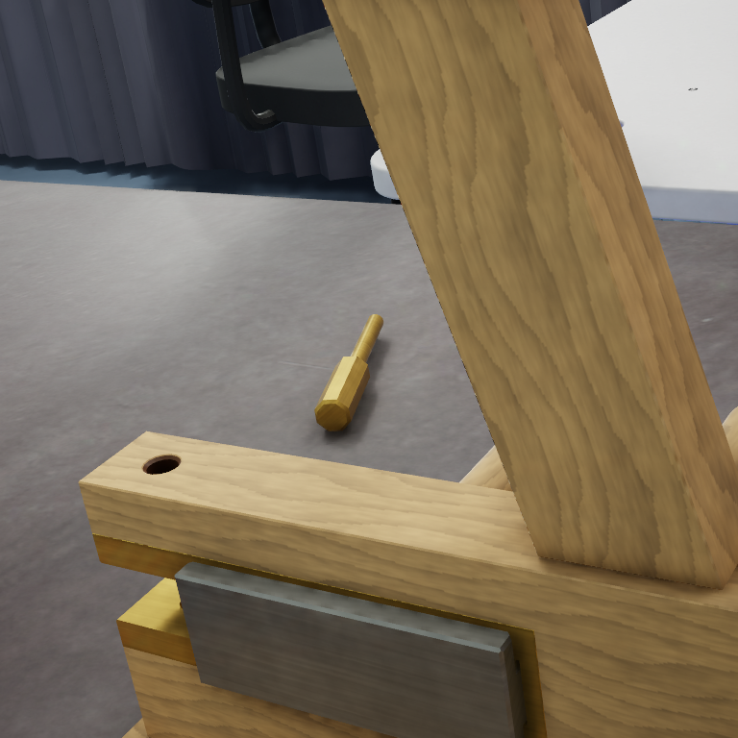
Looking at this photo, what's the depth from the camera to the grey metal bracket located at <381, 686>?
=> 25.2 cm or so.
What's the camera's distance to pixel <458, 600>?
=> Somewhere near 24.0 cm.
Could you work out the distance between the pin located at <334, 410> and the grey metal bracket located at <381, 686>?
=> That's roughly 20.8 cm.
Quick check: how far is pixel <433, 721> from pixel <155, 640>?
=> Just about 6.9 cm.
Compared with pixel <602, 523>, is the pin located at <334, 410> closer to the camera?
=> no
